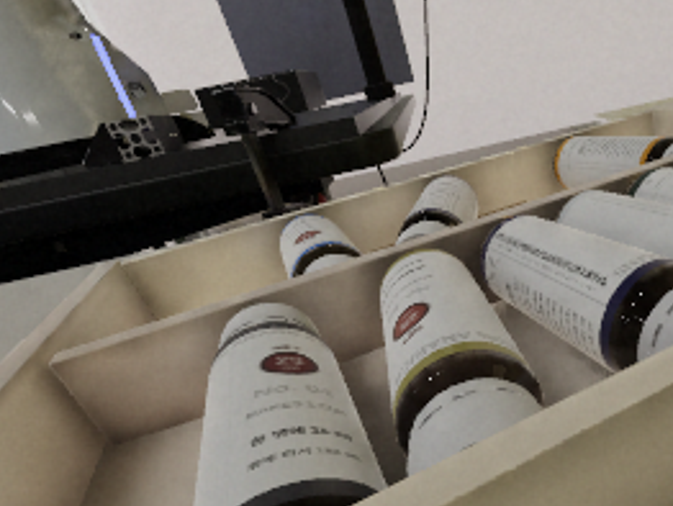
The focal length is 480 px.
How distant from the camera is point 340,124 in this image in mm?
437

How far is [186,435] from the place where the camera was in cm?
12.5

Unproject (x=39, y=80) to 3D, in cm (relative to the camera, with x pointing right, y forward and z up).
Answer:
(-22.7, 59.5, 13.4)

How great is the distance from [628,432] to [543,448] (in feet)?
0.037

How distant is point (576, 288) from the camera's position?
0.266 ft

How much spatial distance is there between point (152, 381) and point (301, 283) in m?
0.040

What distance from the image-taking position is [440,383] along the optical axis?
0.211 ft

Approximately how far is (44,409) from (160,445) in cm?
2.1

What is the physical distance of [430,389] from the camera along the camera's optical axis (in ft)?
0.213

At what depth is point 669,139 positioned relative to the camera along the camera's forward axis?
0.508 ft

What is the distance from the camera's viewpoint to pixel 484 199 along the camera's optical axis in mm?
218

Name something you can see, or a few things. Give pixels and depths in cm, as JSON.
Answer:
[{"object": "white bottle", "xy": [425, 355], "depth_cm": 7.1}]

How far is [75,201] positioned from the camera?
1.633ft

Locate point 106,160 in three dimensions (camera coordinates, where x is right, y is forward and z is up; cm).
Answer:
(-15.8, 50.9, 5.9)
